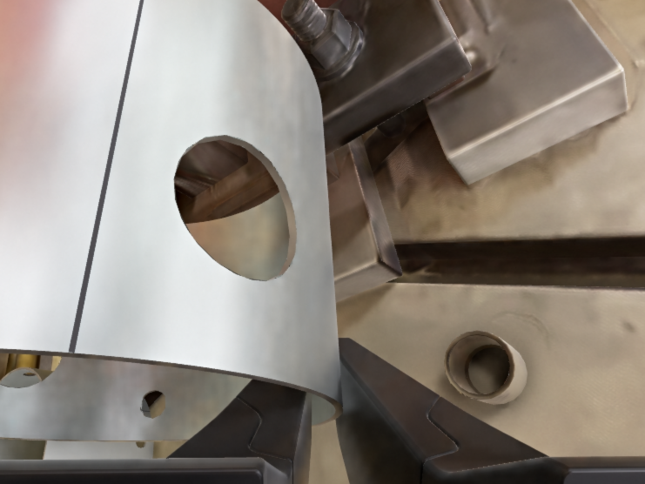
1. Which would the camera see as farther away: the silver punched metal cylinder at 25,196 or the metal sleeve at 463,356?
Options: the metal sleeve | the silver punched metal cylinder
the metal sleeve
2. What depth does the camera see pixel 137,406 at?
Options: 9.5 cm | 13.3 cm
13.3 cm
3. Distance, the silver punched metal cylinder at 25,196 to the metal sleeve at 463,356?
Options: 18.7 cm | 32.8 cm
18.7 cm
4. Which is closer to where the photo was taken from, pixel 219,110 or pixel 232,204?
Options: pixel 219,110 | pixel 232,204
pixel 219,110
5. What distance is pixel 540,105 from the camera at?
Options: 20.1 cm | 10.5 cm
20.1 cm
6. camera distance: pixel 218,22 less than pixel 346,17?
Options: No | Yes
Yes
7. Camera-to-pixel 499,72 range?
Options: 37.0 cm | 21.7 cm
21.7 cm
